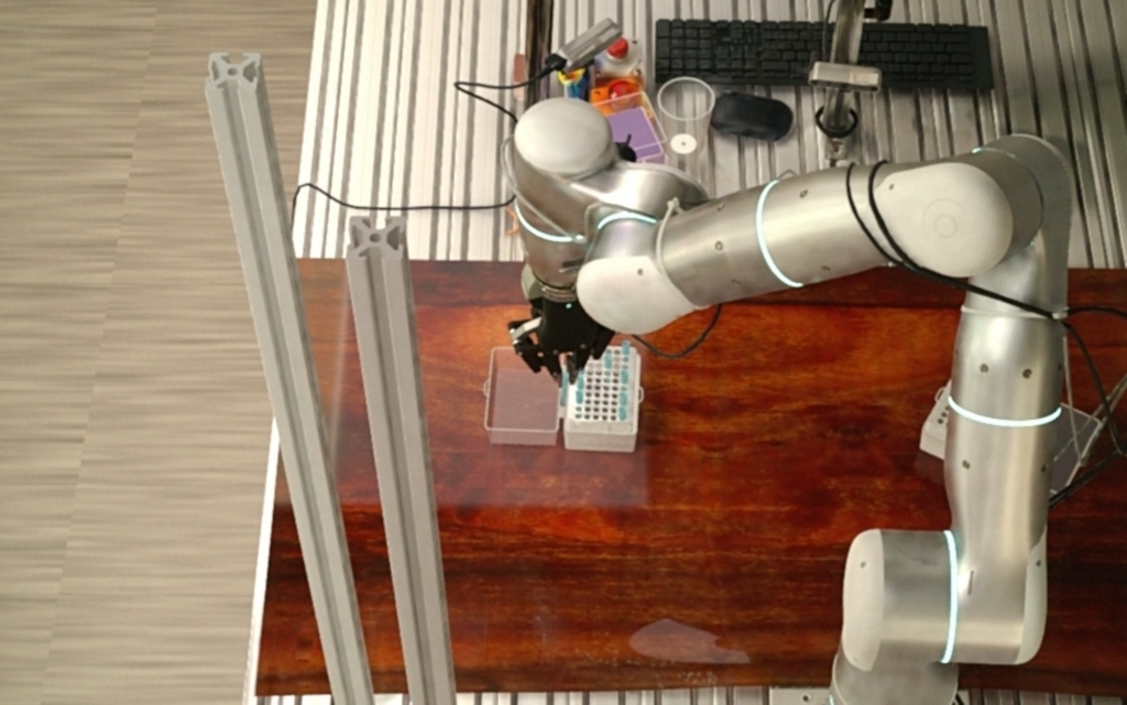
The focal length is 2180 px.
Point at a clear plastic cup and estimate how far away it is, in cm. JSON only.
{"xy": [678, 119], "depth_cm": 280.5}
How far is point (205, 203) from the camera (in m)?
3.816
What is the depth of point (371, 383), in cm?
125.1
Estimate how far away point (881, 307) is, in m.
2.745
